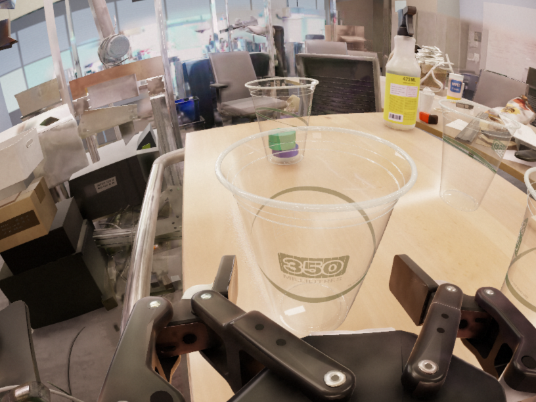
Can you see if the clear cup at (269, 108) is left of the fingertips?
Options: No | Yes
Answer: Yes
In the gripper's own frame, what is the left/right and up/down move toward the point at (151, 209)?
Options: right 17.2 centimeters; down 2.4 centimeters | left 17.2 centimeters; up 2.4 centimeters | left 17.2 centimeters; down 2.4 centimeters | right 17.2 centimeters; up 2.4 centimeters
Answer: left 17.2 centimeters; down 2.4 centimeters
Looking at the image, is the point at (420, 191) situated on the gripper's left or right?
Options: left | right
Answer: right
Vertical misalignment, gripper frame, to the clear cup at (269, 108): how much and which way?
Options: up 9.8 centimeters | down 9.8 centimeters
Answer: up 9.8 centimeters
